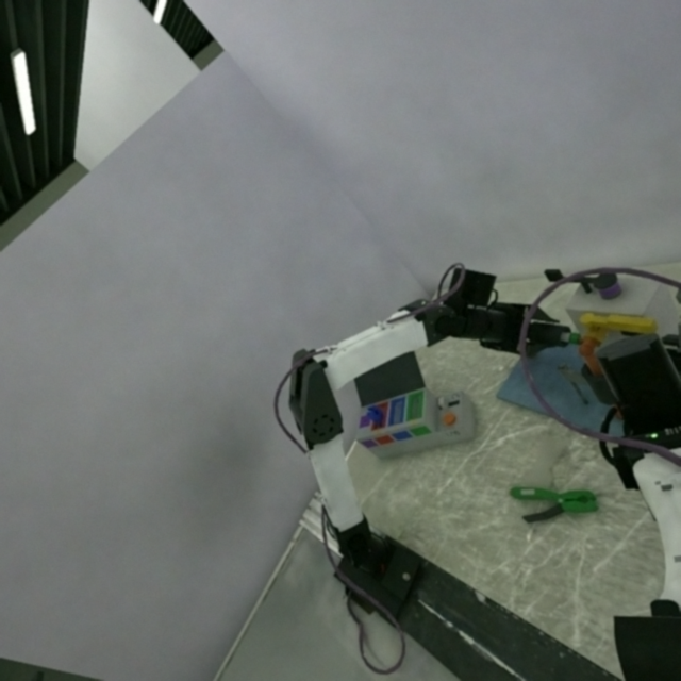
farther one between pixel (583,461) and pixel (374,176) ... pixel (374,176)
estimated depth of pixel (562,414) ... 72.3 cm
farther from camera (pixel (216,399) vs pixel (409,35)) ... pixel (216,399)
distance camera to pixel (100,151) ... 168.5 cm
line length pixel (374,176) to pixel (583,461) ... 78.1 cm
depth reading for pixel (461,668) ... 59.1 cm
